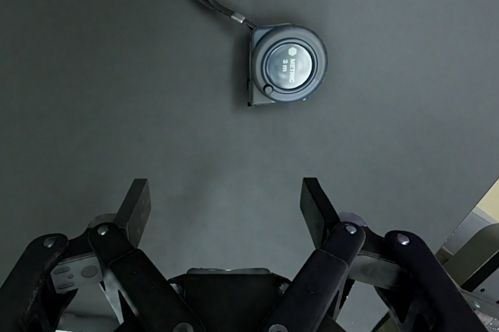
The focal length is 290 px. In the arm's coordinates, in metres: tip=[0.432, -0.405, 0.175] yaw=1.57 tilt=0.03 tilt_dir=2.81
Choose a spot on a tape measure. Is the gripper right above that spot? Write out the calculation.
Tape measure: pixel (297, 55)
Where the gripper would land: (224, 123)
Gap right in the image ≈ 0.055 m
Gap up in the image ≈ 0.066 m
Image right, in the arm's axes = (cos(yaw), sin(yaw)) = (cos(1.57), sin(1.57)) = (0.001, 1.000)
Image up, in the arm's axes = (-sin(yaw), cos(yaw)) = (-1.000, 0.001)
Move = gap right × image right + gap up × image up = 0.055 × (0.001, 1.000) + 0.066 × (-1.000, 0.001) = (-0.066, 0.055) m
Target = tip + move = (0.432, -0.405) + (-0.066, 0.055) = (0.366, -0.350) m
Distance to move = √((-0.066)² + 0.055²) = 0.086 m
Lined up (within 0.02 m)? 0.086 ≥ 0.02, so no
